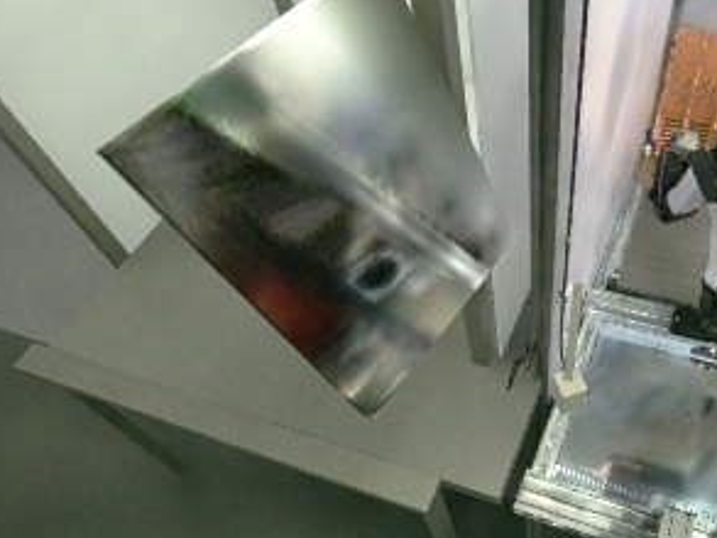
(1) What is the range offset of the surface at (81, 324) behind the surface at (679, 526), in feet?
Solution: 2.5 feet
(2) What is the range offset of the orange file organizer at (688, 52) behind the surface at (691, 179), in feet?
Solution: 1.4 feet
(3) What is the range offset of the surface at (573, 429) behind the surface at (532, 155), in feet?
Solution: 1.2 feet
(4) distance from camera to the surface at (456, 397), in feet?
Solution: 4.4 feet
(5) Along the viewing direction, how far away is the surface at (635, 407), in feet?
Solution: 4.0 feet
